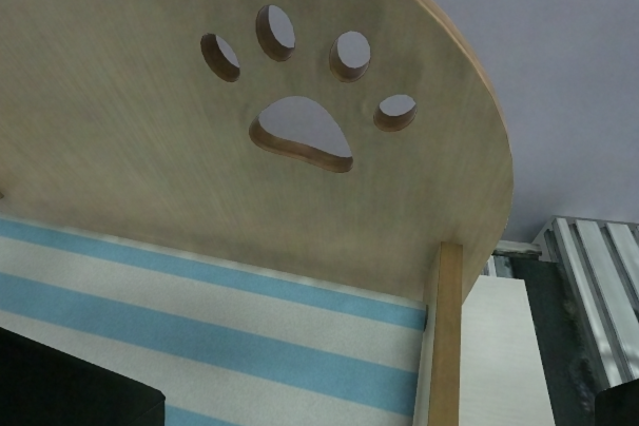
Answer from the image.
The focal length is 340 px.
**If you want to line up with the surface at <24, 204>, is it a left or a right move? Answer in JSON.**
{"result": "left"}

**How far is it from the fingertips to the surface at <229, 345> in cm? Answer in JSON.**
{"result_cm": 13.5}

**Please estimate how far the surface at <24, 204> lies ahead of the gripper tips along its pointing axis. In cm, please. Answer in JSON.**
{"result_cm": 21.3}

